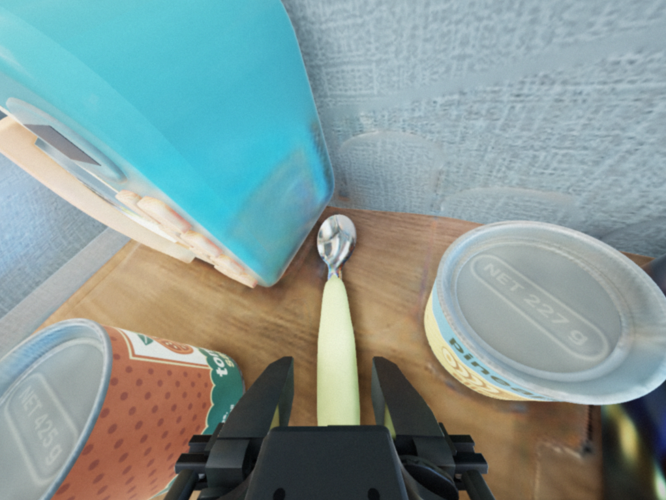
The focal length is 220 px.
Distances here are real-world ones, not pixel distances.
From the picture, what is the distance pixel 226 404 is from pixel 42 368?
75 millimetres

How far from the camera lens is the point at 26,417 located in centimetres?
7.8

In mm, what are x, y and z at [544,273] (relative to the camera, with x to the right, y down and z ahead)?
(85, 10, 89)

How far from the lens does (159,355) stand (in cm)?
9.6

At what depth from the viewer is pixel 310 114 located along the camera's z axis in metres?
0.127

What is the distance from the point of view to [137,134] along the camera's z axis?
6.5cm

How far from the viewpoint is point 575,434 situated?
0.097 m

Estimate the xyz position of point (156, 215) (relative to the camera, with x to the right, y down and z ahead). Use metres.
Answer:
(-0.073, -0.014, 0.092)

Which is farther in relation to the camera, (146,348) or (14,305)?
(14,305)

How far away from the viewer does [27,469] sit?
2.71 inches

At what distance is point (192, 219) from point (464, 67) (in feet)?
0.453

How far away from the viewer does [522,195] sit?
0.138 metres

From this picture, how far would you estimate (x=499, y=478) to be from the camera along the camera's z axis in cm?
9.6

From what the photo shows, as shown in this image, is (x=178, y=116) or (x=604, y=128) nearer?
(x=178, y=116)

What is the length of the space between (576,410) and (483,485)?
2.97 inches

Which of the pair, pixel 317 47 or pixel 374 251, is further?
pixel 374 251

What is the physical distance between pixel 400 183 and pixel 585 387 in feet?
0.472
